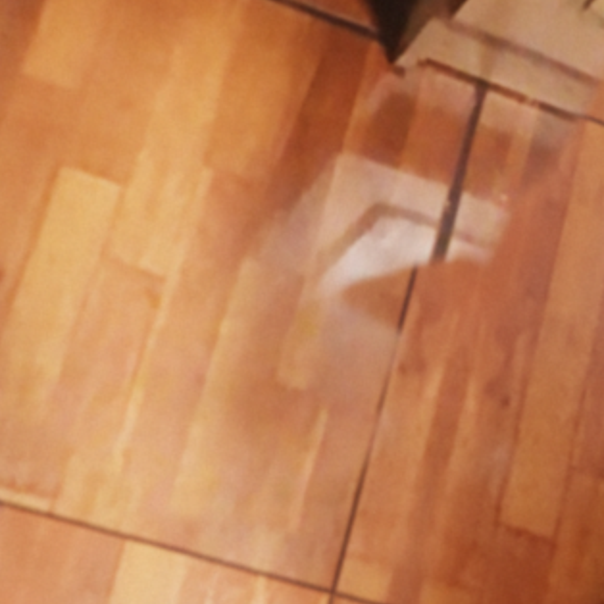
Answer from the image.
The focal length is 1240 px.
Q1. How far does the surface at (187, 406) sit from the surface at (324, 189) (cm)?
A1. Around 21.1cm, point to point.

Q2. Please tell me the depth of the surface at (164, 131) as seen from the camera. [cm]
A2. About 99.6cm.

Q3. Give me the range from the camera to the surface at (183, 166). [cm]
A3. The depth is 99.2cm.

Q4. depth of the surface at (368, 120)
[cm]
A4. Maybe 103.6cm.

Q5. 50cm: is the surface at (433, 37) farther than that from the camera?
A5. yes

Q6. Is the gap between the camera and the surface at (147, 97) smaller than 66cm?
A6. no

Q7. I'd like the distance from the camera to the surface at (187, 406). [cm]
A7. Looks like 94.2cm.

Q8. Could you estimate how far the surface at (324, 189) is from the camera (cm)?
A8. It's roughly 101.2cm from the lens.

